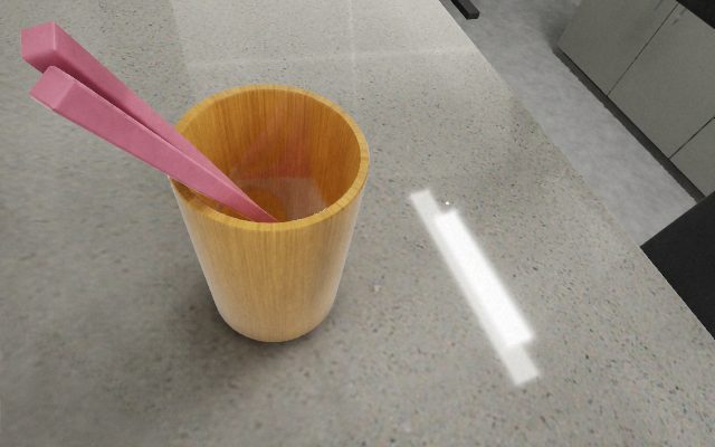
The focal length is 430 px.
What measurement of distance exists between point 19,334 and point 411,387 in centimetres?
22.9

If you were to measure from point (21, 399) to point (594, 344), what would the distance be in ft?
1.135

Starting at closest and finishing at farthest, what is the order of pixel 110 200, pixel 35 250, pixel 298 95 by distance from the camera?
pixel 298 95 < pixel 35 250 < pixel 110 200

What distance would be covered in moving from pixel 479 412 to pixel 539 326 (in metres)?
0.076

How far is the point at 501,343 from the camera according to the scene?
28.2cm

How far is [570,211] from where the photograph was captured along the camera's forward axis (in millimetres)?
356

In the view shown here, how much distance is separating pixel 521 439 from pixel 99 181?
0.328 meters

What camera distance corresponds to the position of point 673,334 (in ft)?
0.996

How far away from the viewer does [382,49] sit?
448 mm

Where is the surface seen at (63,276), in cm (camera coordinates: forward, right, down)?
(26.6, -18.4, 3.3)

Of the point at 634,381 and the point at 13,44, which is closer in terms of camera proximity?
the point at 634,381

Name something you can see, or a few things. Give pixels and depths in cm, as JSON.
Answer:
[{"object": "stick", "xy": [134, 142], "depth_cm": 10.8}]

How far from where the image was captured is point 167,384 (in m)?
0.240

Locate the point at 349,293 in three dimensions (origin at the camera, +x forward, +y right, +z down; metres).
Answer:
(0.286, -0.006, 0.047)

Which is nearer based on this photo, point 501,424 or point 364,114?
point 501,424

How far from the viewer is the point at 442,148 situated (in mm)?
378

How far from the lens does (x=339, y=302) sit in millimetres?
282

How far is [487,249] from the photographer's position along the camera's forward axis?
0.323 meters
